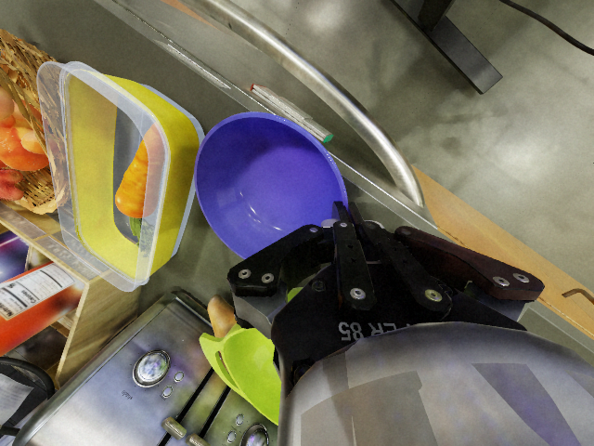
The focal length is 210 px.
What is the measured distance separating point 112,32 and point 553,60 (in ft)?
3.75

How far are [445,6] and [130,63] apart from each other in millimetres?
717

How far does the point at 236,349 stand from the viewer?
250 millimetres

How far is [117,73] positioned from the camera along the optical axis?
0.23 meters

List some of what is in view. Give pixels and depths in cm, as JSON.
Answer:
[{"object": "yellow plastic container", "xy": [85, 106], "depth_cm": 20.0}]

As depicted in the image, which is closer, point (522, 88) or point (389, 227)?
point (389, 227)

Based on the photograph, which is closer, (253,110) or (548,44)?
(253,110)

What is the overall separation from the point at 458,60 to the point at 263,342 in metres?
0.97

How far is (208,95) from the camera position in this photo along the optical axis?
8.02 inches

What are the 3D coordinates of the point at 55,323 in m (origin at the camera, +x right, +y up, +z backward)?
(-0.387, -0.161, -0.344)

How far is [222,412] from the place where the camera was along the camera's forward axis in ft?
0.94

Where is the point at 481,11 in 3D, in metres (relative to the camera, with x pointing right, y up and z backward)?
(0.585, 0.671, -0.682)

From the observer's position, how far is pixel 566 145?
2.462 feet

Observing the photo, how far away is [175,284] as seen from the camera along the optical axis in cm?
36.7

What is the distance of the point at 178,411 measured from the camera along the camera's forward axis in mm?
268

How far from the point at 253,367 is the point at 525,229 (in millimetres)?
1200

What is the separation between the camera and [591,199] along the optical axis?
79.0 centimetres

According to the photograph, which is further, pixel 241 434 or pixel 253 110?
pixel 241 434
